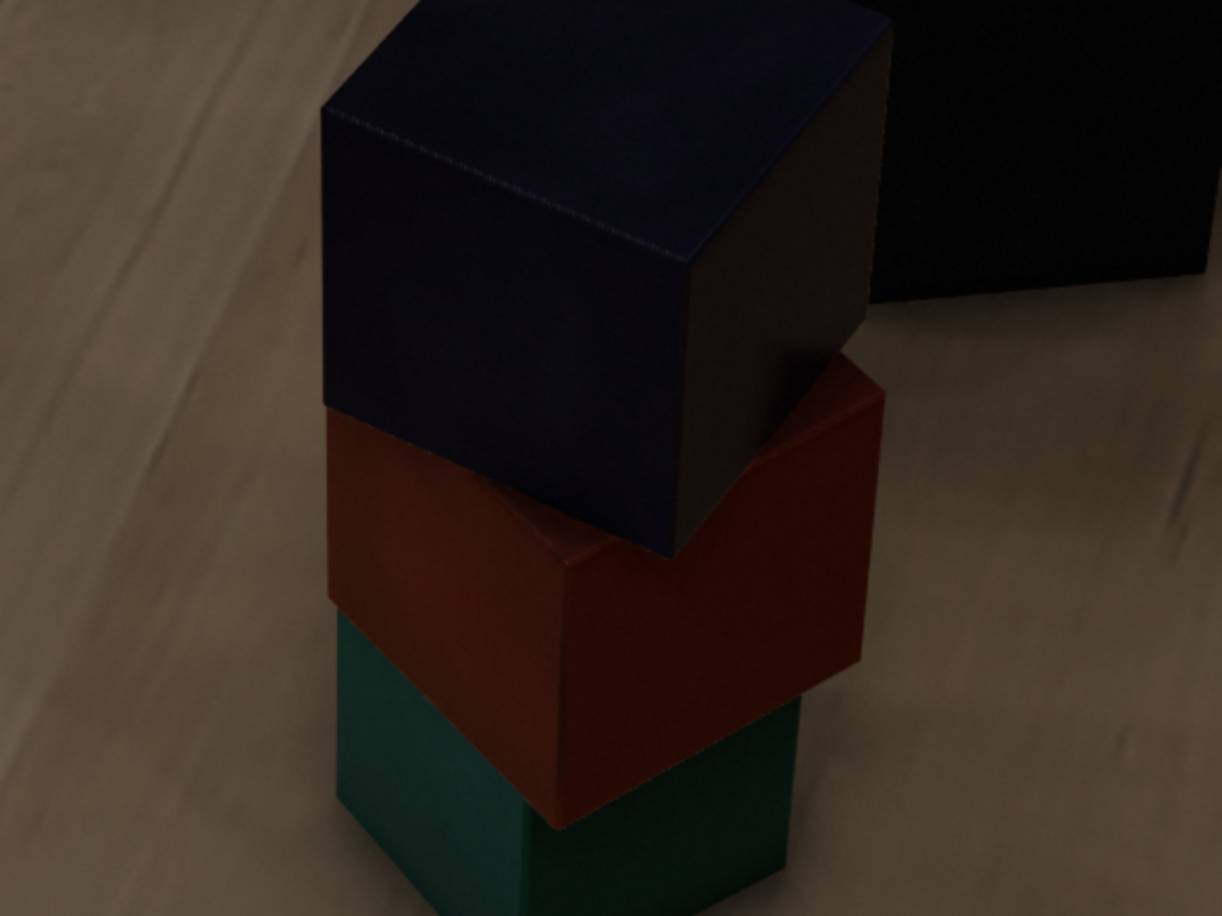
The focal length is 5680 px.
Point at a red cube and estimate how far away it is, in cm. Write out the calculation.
Pixel: (769, 615)
Opposite edges: (358, 628), (869, 572)
Size in pixels = √((869 − 358)² + (628 − 572)²) = 514 px
True size ≈ 6.7 cm
Depth = focal length × true size / size in pixels = 5680 × 6.7 / 514 = 74.0 cm
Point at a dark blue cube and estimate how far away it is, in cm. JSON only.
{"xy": [633, 159], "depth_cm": 65.5}
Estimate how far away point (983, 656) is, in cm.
79.6
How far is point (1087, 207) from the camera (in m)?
0.832
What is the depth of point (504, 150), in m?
0.657
